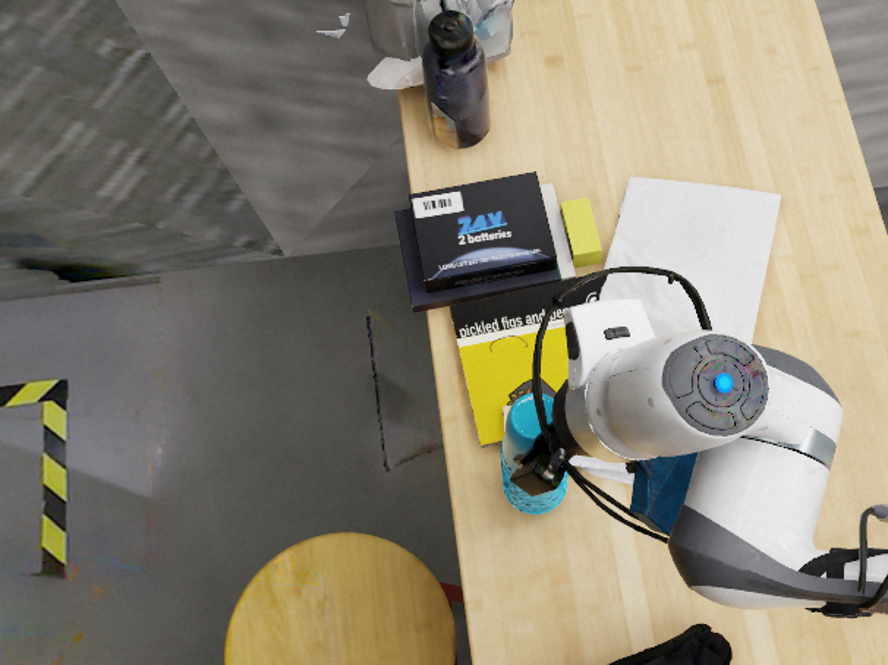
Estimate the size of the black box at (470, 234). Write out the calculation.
Physical span ~ 16.2 cm
Edges: (417, 244), (547, 220)
Span in pixels = sqrt((547 - 417)**2 + (244 - 220)**2) = 132 px
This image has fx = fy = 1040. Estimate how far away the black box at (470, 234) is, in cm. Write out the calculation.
Depth = focal length * physical span / span in pixels = 1040 * 16.2 / 132 = 127.6 cm
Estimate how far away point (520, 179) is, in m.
1.297
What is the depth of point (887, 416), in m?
1.245
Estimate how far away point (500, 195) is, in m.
1.290
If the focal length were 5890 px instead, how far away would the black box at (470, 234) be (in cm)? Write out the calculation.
Depth = focal length * physical span / span in pixels = 5890 * 16.2 / 132 = 722.9 cm
